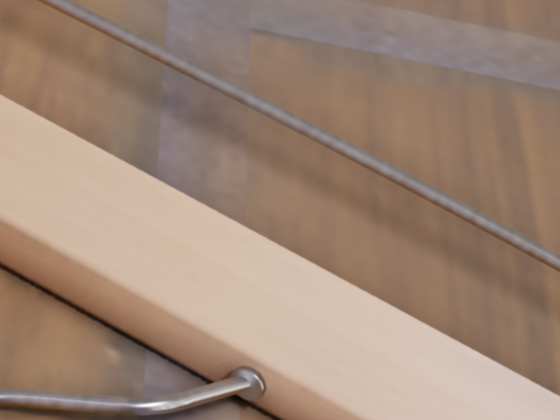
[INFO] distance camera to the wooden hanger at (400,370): 572 millimetres
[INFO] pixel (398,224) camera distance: 629 millimetres
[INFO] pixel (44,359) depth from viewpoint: 574 millimetres
